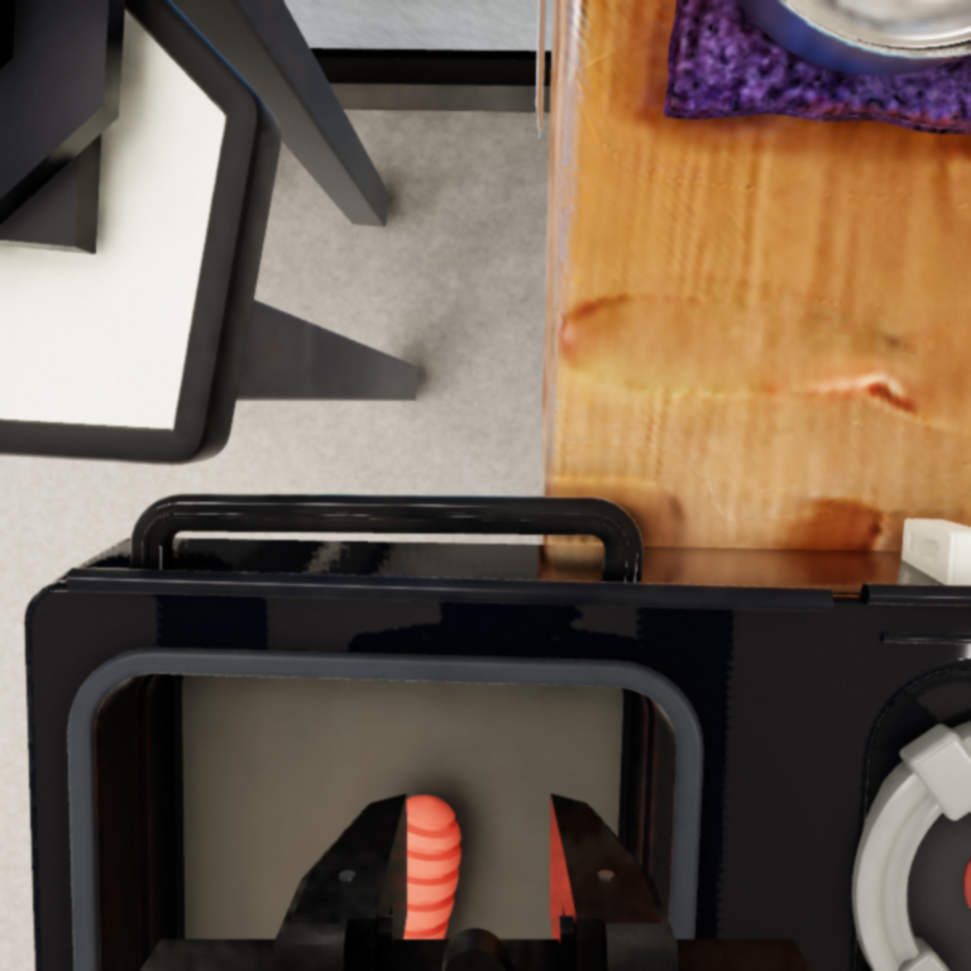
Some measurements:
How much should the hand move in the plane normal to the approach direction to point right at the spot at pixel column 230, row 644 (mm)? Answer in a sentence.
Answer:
Aligning the claw with the spot at pixel column 230, row 644 in the gripper's own frame takes 59 millimetres to the left and 36 millimetres up.
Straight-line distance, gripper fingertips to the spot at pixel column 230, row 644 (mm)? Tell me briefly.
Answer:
Something like 76 millimetres.
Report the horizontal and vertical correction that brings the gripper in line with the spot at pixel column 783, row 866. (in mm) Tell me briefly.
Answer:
Roughly 73 millimetres to the right and 18 millimetres down.
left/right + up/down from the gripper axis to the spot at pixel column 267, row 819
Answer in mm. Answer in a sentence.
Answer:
To line the gripper up with the spot at pixel column 267, row 819 in its own frame, it should move 61 millimetres to the left and 24 millimetres down.
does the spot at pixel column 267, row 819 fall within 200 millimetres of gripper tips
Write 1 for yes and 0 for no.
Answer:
1
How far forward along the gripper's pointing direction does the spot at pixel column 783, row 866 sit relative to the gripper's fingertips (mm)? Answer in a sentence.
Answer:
That'd be 31 millimetres.
